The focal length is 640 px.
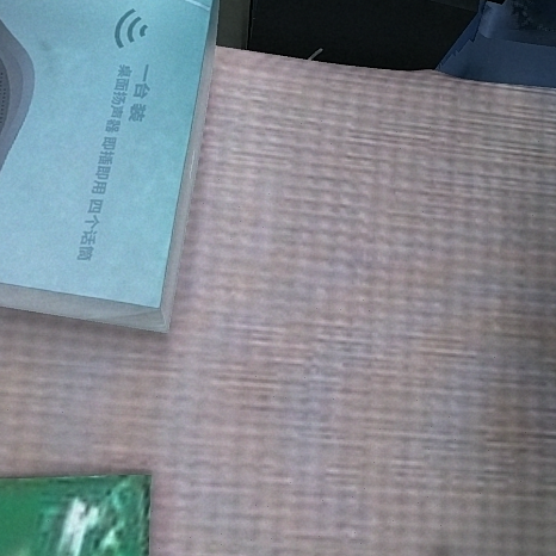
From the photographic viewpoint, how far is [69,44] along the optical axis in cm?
26.6

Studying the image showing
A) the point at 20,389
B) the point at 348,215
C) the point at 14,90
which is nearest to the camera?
the point at 14,90

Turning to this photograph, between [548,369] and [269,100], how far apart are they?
228 millimetres

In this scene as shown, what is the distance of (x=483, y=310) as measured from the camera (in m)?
0.38

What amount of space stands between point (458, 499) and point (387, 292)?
4.76 inches

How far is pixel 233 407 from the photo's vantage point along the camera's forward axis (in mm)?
349

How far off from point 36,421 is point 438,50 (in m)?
0.36

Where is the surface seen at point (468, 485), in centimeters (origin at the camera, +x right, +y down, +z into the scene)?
(10.6, 11.5, 35.9)

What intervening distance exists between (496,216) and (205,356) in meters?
0.19

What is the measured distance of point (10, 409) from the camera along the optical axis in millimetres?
333

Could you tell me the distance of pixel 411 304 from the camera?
14.69 inches

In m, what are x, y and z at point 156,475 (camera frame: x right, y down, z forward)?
(-0.064, 0.104, 0.337)

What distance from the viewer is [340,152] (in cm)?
38.4

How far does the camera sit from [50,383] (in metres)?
0.34

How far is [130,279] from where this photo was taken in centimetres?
25.2

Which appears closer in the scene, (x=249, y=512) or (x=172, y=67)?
(x=172, y=67)

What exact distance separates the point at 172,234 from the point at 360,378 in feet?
0.51

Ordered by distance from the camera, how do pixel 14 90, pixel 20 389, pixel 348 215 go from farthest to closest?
pixel 348 215 → pixel 20 389 → pixel 14 90

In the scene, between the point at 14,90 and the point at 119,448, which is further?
the point at 119,448

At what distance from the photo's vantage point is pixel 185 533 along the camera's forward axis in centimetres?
33.4

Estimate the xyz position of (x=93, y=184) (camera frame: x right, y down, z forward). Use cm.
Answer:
(-7.4, -3.7, 25.7)

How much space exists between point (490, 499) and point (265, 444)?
13.0 centimetres

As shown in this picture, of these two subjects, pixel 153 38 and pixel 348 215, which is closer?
pixel 153 38
